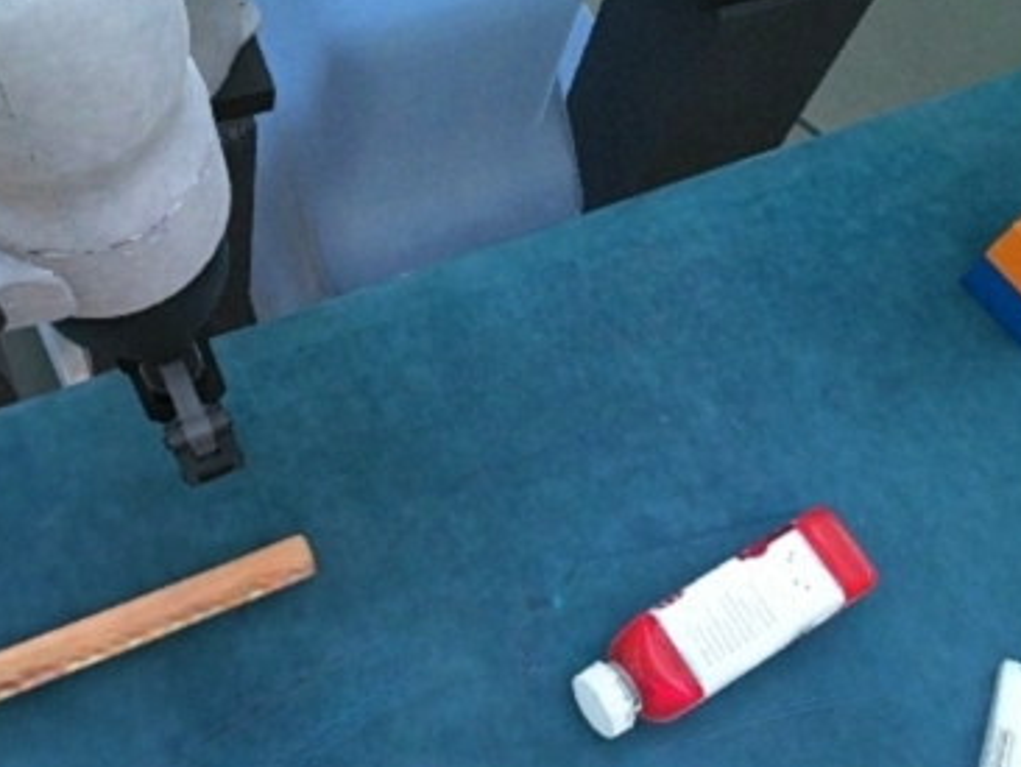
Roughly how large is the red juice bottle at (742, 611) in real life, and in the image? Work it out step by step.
Physical size ≈ 16.9 cm
Endpoints: (622, 689), (853, 540)
Size in the image = √((853 − 622)² + (689 − 540)²) = 275 px
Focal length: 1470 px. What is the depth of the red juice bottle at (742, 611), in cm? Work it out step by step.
Distance = focal length × physical size ÷ size in the image = 1470 × 16.9 ÷ 275 = 90.3 cm
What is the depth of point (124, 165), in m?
0.423
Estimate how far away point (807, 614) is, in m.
0.864
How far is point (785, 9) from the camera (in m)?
1.111
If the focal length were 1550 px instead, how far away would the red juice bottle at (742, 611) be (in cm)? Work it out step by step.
Distance = focal length × physical size ÷ size in the image = 1550 × 16.9 ÷ 275 = 95.3 cm
